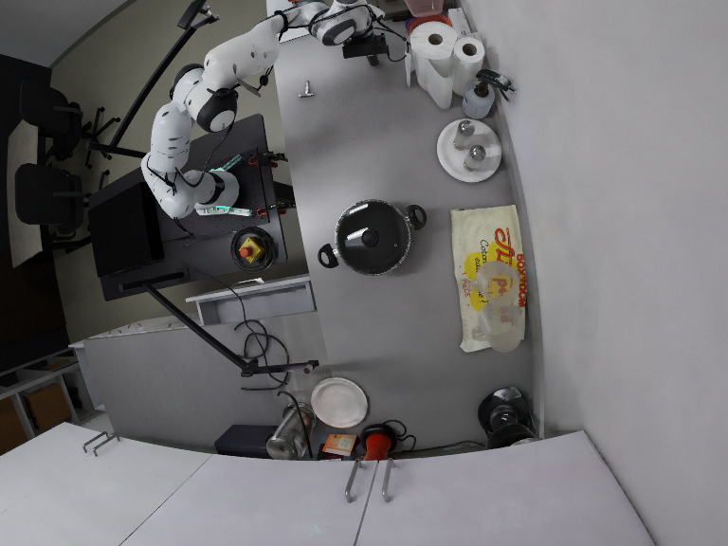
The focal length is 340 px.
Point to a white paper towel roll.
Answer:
(472, 64)

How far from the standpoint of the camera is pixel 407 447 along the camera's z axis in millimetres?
1273

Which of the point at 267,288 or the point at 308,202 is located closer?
the point at 308,202

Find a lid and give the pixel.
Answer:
(370, 226)

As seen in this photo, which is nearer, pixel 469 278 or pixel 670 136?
pixel 670 136

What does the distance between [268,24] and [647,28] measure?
80.6 cm

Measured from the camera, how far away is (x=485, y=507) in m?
0.52

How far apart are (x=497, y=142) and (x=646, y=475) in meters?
1.04

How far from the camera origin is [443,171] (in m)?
1.11

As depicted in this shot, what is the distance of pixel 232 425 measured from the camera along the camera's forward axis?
1407 millimetres

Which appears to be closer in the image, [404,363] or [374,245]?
[374,245]

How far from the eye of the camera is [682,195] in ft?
0.90

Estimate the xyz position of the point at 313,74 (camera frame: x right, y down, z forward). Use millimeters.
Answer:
(-195, -763, 1153)

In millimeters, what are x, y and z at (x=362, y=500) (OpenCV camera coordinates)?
(-3, 489, 625)

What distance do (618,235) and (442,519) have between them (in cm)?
60.2

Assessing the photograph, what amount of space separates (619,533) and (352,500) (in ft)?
1.77

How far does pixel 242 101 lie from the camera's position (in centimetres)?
216.6

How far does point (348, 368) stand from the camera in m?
1.27

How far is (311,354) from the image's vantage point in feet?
4.25

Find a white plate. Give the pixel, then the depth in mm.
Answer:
[325, 402], 1311 mm
